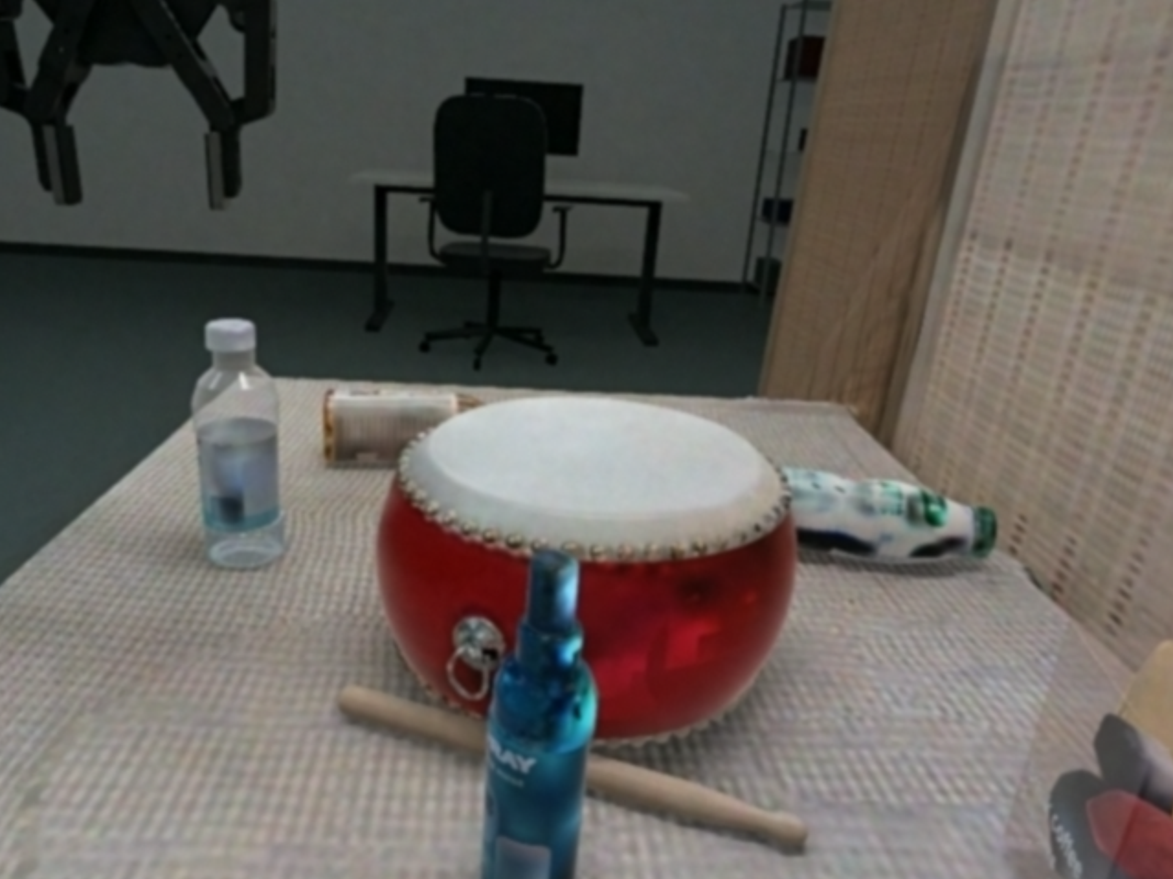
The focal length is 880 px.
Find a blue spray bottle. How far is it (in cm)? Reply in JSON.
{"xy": [542, 729], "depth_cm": 31.7}
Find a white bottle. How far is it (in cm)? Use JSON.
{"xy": [907, 518], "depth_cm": 64.0}
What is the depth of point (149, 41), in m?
0.414
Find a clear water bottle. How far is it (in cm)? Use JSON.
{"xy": [234, 446], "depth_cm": 57.4}
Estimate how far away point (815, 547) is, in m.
0.664
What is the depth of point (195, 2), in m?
0.410
